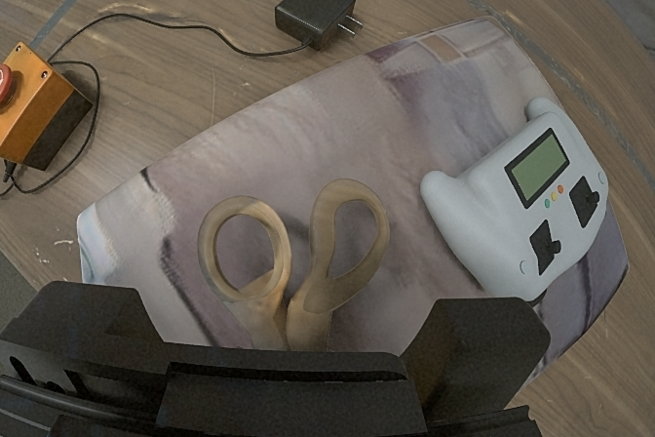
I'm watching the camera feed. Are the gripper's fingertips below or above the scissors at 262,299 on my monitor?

Below.

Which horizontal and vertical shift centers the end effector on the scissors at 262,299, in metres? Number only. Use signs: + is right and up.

-0.008, +0.029

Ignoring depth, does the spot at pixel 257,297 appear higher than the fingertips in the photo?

Yes.

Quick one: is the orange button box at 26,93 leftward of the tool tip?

Yes.

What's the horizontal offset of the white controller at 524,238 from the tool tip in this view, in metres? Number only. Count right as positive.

+0.134

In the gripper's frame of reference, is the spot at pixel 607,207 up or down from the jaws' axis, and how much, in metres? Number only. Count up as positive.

+0.055

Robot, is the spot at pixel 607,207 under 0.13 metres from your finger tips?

No.

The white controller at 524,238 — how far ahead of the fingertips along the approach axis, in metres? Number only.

0.030

